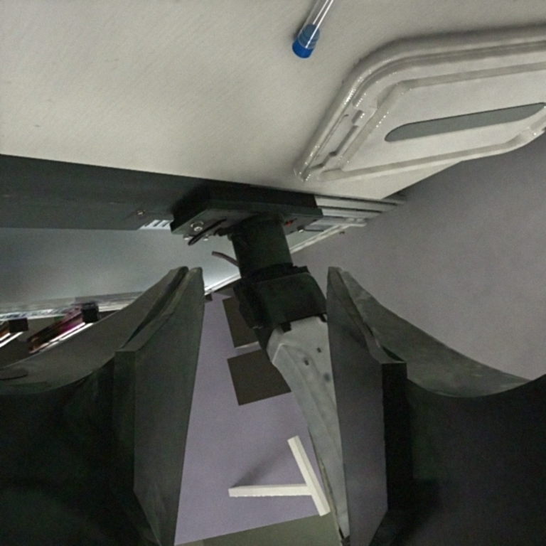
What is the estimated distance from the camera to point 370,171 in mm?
547

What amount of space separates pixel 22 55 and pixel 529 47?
0.341 meters

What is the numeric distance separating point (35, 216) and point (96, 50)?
0.770ft

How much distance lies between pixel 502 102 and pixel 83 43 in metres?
0.358

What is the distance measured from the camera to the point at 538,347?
690mm

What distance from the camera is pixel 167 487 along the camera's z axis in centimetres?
10.2

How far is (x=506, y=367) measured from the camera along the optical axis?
0.719 m

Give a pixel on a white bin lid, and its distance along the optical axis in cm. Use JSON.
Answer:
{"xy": [500, 99], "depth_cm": 44.9}

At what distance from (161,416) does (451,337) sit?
742mm

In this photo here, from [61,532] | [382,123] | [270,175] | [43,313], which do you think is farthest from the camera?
[43,313]

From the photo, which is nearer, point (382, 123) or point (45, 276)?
point (382, 123)

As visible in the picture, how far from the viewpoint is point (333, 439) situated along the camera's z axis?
1.493 ft

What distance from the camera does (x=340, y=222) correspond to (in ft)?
2.618

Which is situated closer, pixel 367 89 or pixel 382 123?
pixel 367 89

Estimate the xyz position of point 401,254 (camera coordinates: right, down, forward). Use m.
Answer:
(0.204, -0.029, 0.818)

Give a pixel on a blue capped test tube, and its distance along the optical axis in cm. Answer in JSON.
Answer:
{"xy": [306, 37], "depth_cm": 30.0}

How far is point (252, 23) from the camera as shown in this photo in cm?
29.1

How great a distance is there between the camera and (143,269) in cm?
76.0

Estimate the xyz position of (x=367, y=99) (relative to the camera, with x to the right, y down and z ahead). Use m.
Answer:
(0.070, -0.128, 0.378)
